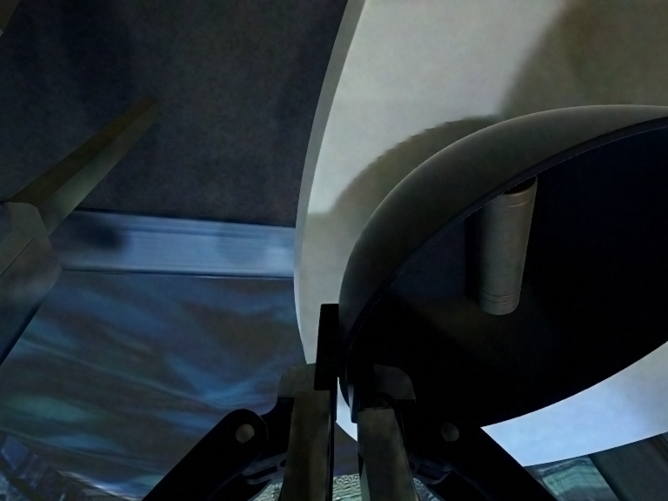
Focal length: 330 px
In this picture, how far from the camera is pixel (622, 236)? Roughly 0.166m.
Range to pixel (170, 21)? Roughly 0.693m.
Is pixel (424, 323) farther from the camera than pixel (392, 199), or is it the other way around? Pixel (424, 323).
camera to pixel (403, 357) distance pls Roughly 0.193m.
Report the point-to-point distance between pixel (170, 21) and pixel (403, 357). Roughly 0.839m.
how far between pixel (564, 210) and pixel (421, 373) Roughly 0.120m.
how far away is pixel (564, 210) from the camera in this shot Roughly 0.175m.
